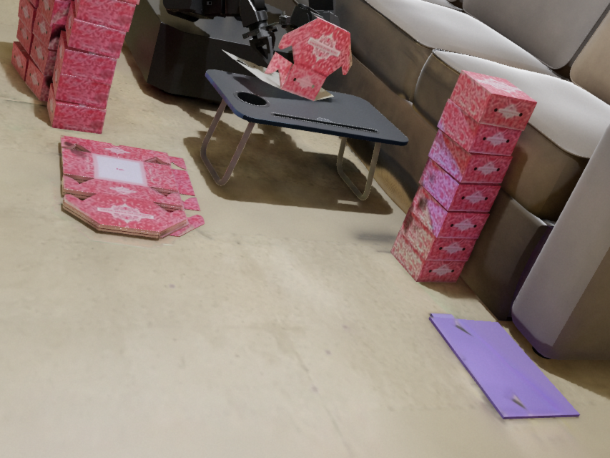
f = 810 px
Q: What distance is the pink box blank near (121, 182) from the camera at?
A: From where the picture was taken, the pink box blank near (121, 182) is about 2.05 m away.
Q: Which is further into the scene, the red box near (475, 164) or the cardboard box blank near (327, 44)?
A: Of the red box near (475, 164) and the cardboard box blank near (327, 44), the one with the larger depth is the cardboard box blank.
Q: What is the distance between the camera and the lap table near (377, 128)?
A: Along the camera's viewing axis, the lap table near (377, 128) is 2.35 m out.
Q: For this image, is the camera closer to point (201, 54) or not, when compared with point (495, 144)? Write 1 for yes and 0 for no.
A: 0
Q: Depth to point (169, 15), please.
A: Looking through the camera, point (169, 15) is about 2.65 m away.
